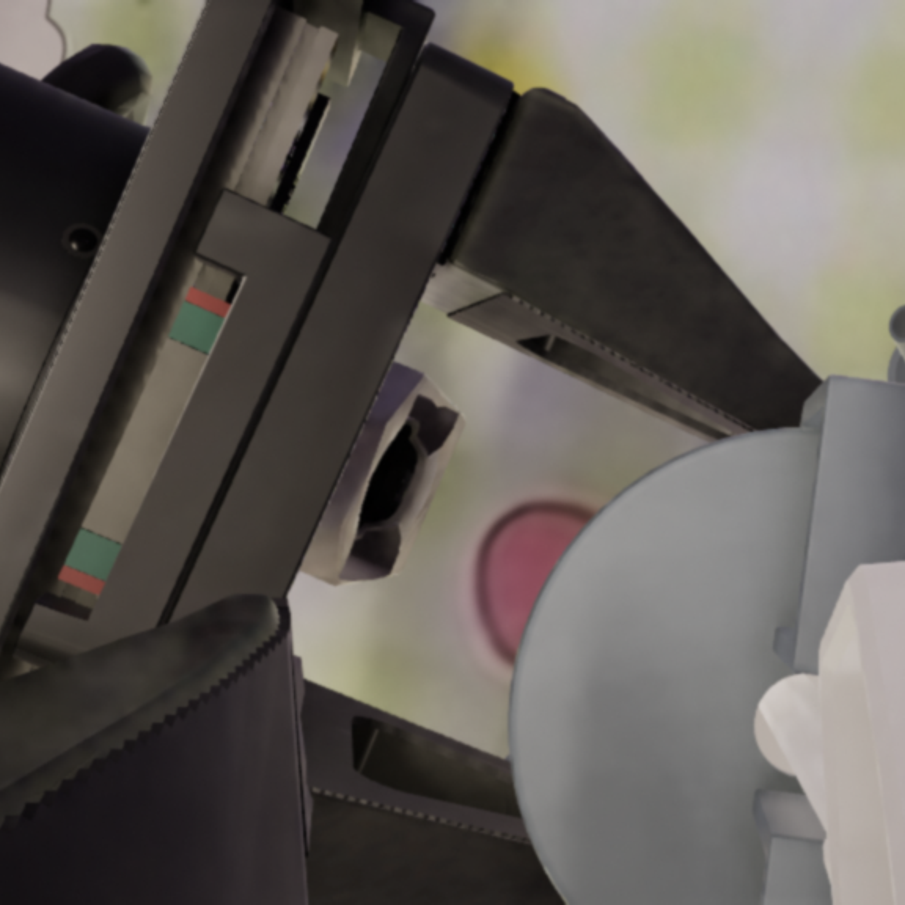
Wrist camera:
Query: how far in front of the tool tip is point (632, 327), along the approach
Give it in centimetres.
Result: Approx. 9.9 centimetres.
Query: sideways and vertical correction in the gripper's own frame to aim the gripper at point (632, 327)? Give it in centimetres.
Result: Move the gripper 0.8 centimetres to the left and 2.0 centimetres down.
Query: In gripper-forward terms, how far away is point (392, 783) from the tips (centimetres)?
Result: That'd be 11.3 centimetres.
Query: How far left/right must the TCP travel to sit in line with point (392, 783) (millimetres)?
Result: Around 37 millimetres to the left.
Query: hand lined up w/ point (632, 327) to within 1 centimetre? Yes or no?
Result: no
